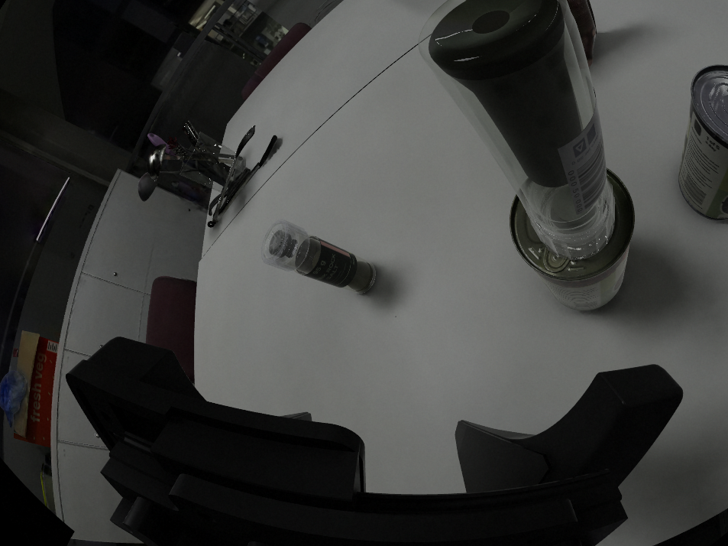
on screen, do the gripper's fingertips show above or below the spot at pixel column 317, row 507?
The gripper's fingertips appear above the spot at pixel column 317, row 507 in the photo.
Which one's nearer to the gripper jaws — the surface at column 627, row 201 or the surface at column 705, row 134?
That would be the surface at column 627, row 201.
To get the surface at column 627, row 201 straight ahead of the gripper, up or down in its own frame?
Go up.
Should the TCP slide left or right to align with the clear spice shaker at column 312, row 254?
I'd say left.
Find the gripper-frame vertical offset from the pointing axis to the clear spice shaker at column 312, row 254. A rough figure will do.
Move the gripper 3 cm up.
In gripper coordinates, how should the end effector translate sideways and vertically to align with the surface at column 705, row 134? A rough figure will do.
You'd move 20 cm right and 16 cm up.
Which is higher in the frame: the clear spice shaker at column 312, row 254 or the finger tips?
In the frame, the clear spice shaker at column 312, row 254 appears higher than the finger tips.
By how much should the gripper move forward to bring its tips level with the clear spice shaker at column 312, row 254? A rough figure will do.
18 cm in the pointing direction.
